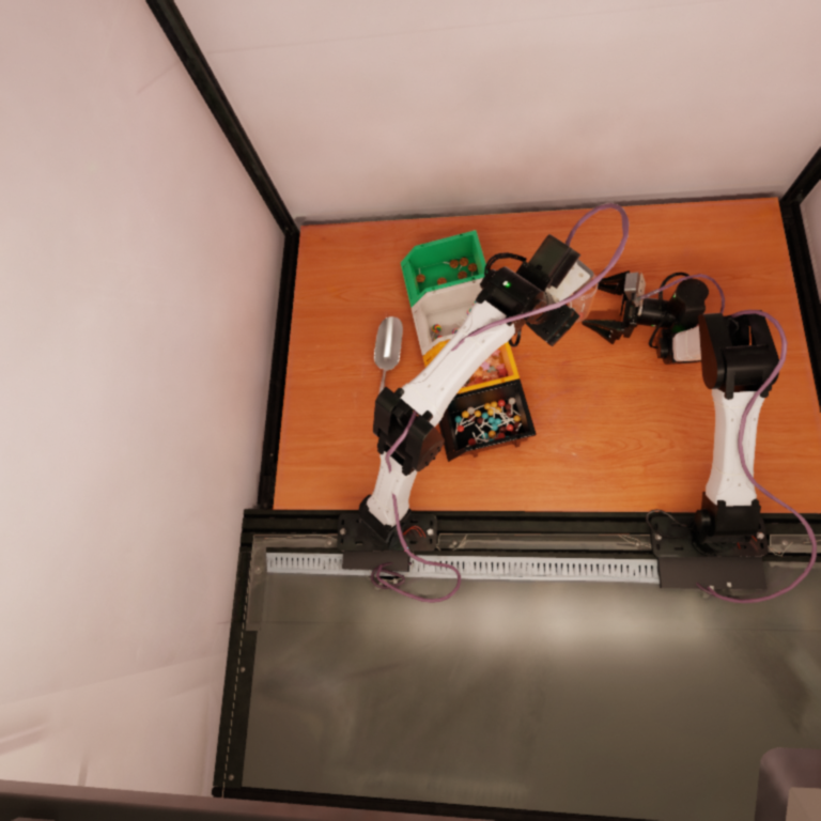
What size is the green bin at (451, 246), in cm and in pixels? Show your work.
Real span ≈ 18.6 cm
Edges: (404, 279), (483, 256)
Apparent span = √((483 - 404)² + (279 - 256)²) = 82 px
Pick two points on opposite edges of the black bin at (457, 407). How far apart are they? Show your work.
Real span ≈ 12.7 cm
Edges: (477, 389), (492, 448)
Apparent span = √((492 - 477)² + (448 - 389)²) = 61 px
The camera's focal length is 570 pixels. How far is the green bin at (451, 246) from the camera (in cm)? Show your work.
Distance = focal length · real span / apparent span = 570 · 18.6 / 82 = 129.3 cm
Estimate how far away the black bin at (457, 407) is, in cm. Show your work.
Distance = focal length · real span / apparent span = 570 · 12.7 / 61 = 118.7 cm
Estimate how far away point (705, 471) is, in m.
1.126
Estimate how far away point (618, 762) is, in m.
1.002
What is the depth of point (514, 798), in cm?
100.7
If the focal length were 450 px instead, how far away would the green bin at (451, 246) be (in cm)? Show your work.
Distance = focal length · real span / apparent span = 450 · 18.6 / 82 = 102.1 cm
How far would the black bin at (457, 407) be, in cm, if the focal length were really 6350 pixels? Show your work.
Distance = focal length · real span / apparent span = 6350 · 12.7 / 61 = 1322.0 cm
